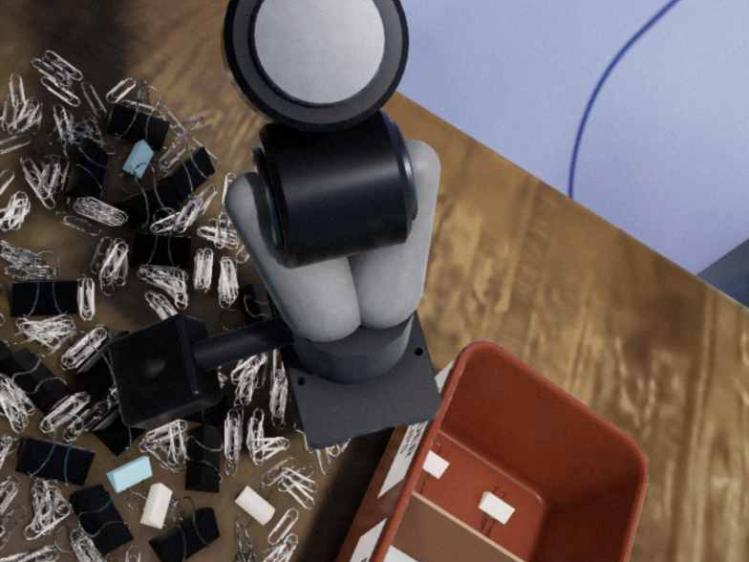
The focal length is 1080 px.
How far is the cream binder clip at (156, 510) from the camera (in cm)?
54.0
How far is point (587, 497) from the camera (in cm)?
65.1
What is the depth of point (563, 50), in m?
1.153
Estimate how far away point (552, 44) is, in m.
1.157
